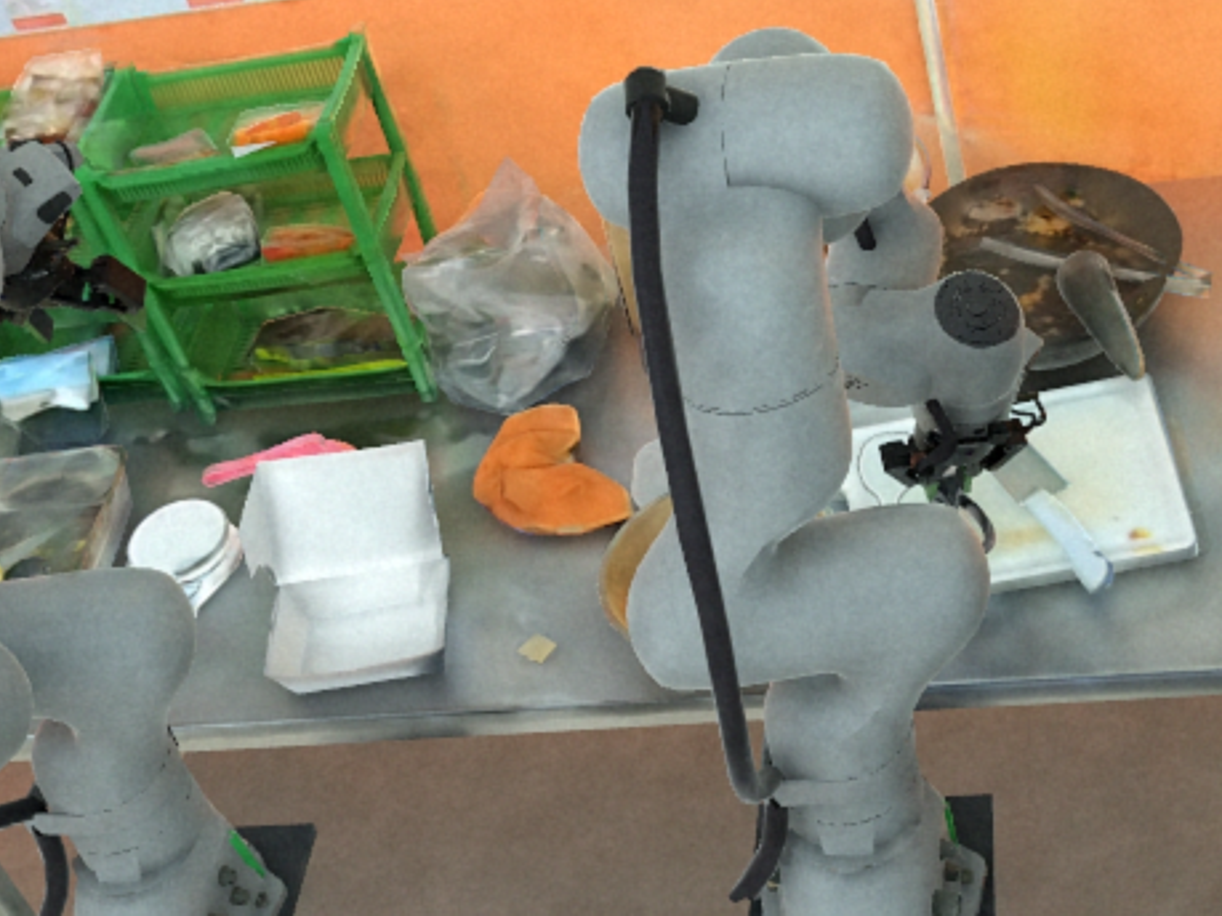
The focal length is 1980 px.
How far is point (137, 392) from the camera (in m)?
2.324
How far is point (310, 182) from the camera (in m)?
2.247
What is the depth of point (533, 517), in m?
2.027
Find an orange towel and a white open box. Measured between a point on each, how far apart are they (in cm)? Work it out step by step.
Orange towel: pixel (536, 446), depth ≈ 206.2 cm
White open box: pixel (387, 552), depth ≈ 198.3 cm
Difference in the image plane ≈ 18.0 cm
Depth difference = 206.2 − 198.3 = 7.9 cm
Distance = √(difference in the image plane² + depth difference²) = √(18.0² + 7.9²) = 19.7 cm
